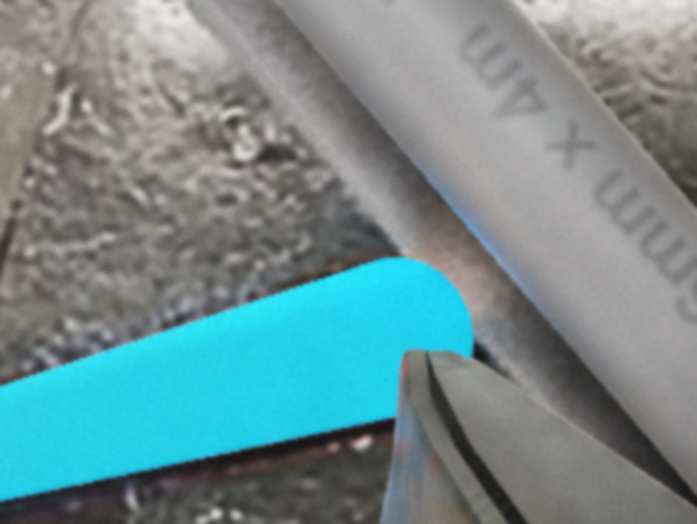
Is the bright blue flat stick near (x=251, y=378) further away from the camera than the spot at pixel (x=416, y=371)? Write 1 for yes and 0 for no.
1
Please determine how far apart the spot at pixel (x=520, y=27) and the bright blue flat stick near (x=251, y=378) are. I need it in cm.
6.4 centimetres
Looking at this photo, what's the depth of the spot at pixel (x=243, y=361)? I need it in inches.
9.1 inches
